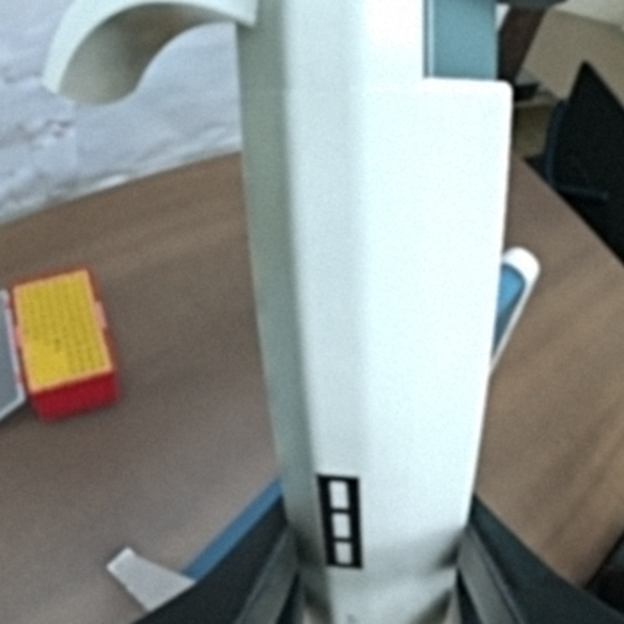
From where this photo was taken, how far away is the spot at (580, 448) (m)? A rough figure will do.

0.59

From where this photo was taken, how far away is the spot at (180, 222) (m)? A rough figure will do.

0.62

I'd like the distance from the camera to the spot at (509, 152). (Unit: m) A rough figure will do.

0.95

